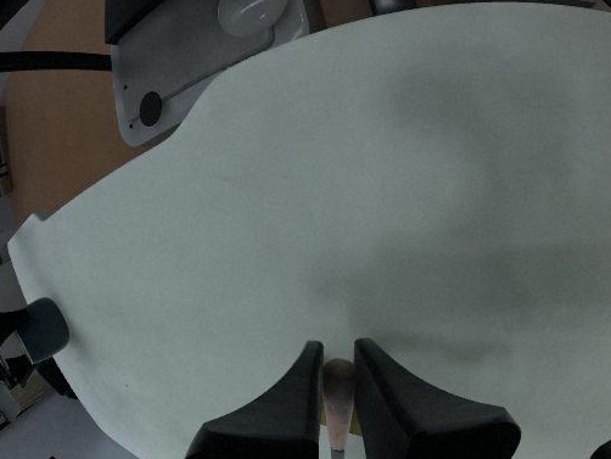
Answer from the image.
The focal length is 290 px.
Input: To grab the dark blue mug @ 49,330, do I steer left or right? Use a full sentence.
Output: To reach the dark blue mug @ 49,330, the hand has to go left.
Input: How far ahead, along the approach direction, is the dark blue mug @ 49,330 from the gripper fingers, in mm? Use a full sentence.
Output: In the pointing direction, the distance still to close between the jaws and the dark blue mug @ 49,330 is 157 millimeters.
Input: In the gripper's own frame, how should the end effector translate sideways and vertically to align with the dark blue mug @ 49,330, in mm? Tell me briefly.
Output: The gripper should go 399 millimeters left and 105 millimeters down.
